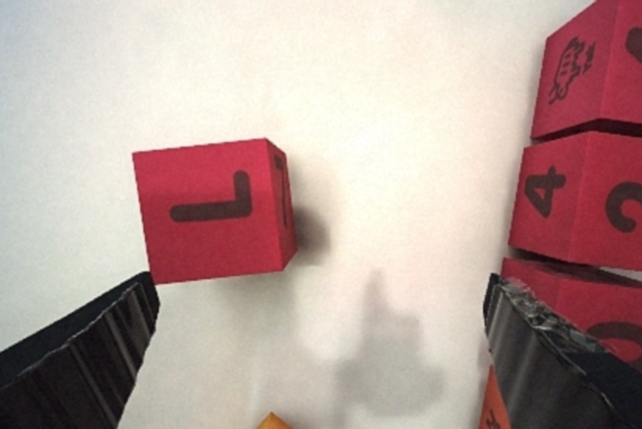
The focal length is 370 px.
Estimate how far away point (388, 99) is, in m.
0.182
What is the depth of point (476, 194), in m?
0.187
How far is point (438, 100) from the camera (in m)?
0.183
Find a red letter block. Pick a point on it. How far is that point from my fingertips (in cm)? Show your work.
Where the fingertips would meet: at (319, 295), depth ≈ 8.8 cm
Red letter block: at (201, 225), depth ≈ 13.6 cm
Ahead = object depth - fingertip depth = 13.6 - 8.8 = 4.8 cm
Right of the fingertips ≈ -4.7 cm
Down from the fingertips ≈ -1.7 cm
Total distance = √(ahead² + right² + down²) = √(4.8² + (-4.7)² + (-1.7)²) = 6.9 cm
